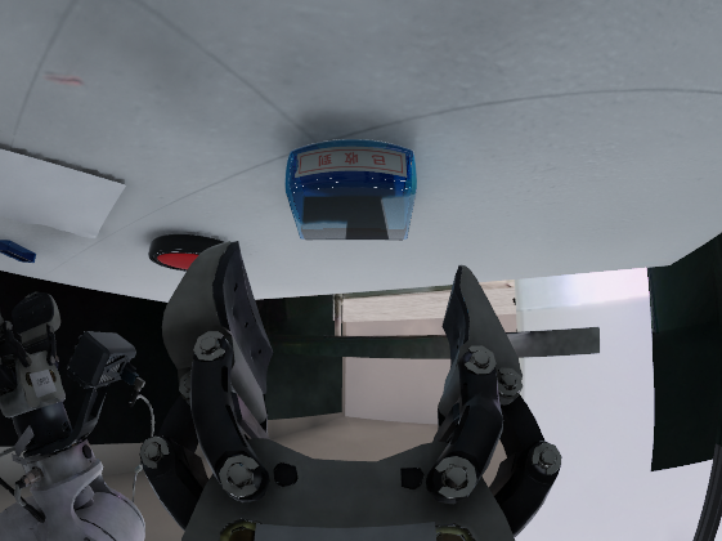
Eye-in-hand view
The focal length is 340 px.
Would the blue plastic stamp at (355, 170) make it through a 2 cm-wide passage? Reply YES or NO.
NO
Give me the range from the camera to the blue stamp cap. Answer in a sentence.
The distance between the camera and the blue stamp cap comes out to 18 cm.
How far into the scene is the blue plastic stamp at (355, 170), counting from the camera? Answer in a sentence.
The blue plastic stamp at (355, 170) lies at roughly 10 cm from the camera.
